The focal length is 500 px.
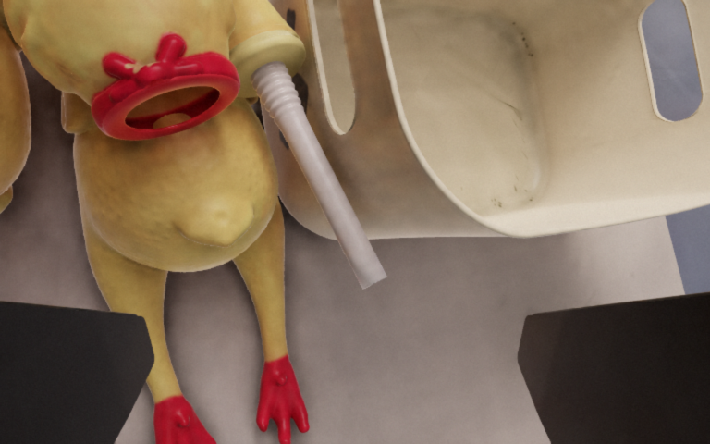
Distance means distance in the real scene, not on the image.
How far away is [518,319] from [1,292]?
1.036ft

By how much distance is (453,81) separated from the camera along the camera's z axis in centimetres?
36.0

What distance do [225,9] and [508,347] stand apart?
0.293 metres

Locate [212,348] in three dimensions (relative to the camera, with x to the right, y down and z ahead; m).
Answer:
(-0.074, 0.066, 0.260)

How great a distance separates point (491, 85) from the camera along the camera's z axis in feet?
1.242

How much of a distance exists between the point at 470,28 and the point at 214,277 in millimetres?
261

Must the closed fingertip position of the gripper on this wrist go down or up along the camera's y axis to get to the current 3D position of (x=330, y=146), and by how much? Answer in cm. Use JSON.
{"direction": "up", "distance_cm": 5.3}

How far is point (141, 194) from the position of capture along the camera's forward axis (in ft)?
0.621

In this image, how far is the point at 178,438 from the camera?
237 mm

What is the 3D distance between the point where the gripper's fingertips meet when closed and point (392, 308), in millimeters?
222

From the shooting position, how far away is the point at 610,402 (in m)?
0.066

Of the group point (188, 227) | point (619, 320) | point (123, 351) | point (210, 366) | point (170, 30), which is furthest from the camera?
point (210, 366)

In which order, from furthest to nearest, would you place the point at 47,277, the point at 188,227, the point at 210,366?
the point at 210,366
the point at 47,277
the point at 188,227

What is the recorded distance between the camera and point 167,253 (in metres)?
0.201

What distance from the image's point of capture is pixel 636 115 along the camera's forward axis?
12.92 inches

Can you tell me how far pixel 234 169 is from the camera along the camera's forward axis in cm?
19.9

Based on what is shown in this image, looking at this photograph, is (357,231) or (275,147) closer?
(357,231)

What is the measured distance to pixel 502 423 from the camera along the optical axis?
0.350 m

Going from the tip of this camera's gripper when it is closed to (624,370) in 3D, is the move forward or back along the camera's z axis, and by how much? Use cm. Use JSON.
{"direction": "back", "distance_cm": 3.6}

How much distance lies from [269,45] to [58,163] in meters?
0.124

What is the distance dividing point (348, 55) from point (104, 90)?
0.080 meters

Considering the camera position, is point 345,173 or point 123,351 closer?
point 123,351

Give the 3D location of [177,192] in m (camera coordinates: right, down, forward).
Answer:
(-0.067, -0.011, 0.190)

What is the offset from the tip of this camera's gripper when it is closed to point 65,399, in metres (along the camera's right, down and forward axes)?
(-0.037, 0.003, -0.028)

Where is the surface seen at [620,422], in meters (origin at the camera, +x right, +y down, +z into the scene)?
(0.034, 0.026, 0.064)

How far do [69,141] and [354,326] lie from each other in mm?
181
